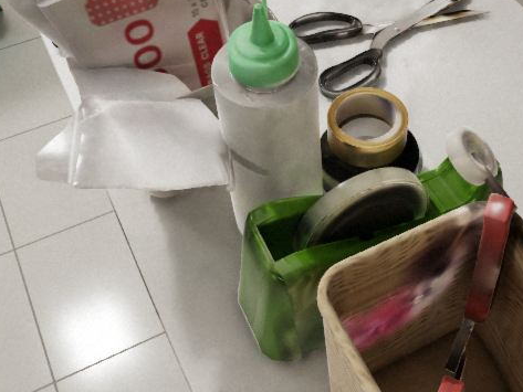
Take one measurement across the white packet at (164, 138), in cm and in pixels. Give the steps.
True span: about 10.9 cm
Edges: (68, 122), (229, 149)
Span in the image = sqrt((229 - 68)^2 + (149 - 122)^2) = 163 px
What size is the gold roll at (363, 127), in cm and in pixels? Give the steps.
True span: about 6.3 cm
Edges: (327, 127), (407, 127)
Span in the image = 407 - 327 = 80 px
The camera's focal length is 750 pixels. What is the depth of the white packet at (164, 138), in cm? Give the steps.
Distance from the camera = focal length * true span / span in the image = 750 * 10.9 / 163 = 50.2 cm
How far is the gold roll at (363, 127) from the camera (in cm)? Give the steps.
Distance from the camera = focal length * true span / span in the image = 750 * 6.3 / 80 = 59.1 cm
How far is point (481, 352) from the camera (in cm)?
54.0
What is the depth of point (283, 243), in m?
0.537
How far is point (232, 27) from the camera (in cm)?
66.3
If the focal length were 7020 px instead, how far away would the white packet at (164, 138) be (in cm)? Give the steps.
Distance from the camera = focal length * true span / span in the image = 7020 * 10.9 / 163 = 469.4 cm
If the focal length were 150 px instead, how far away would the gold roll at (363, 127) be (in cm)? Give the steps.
Distance from the camera = focal length * true span / span in the image = 150 * 6.3 / 80 = 11.8 cm
